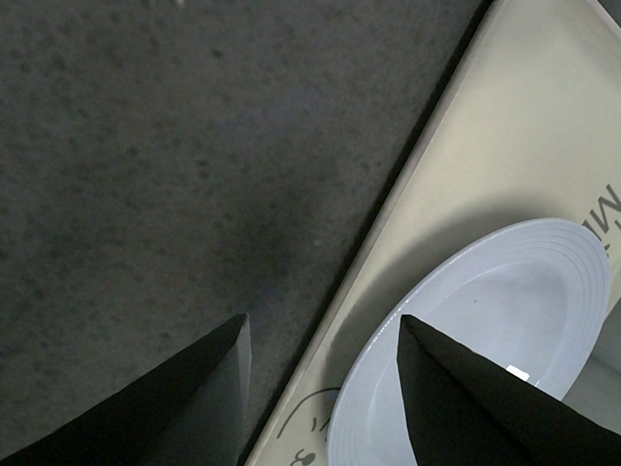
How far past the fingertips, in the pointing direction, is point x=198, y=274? 12.5 centimeters
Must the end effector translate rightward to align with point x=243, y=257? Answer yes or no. No
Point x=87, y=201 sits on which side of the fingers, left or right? Left
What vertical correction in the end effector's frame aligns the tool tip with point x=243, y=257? 6.6 centimeters down
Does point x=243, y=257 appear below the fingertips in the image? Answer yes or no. No
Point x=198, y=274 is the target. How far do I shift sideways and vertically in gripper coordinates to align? 5.4 centimeters left, then 6.9 centimeters down
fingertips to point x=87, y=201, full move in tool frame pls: 8.9 centimeters left, then 2.4 centimeters down, then 10.7 centimeters forward
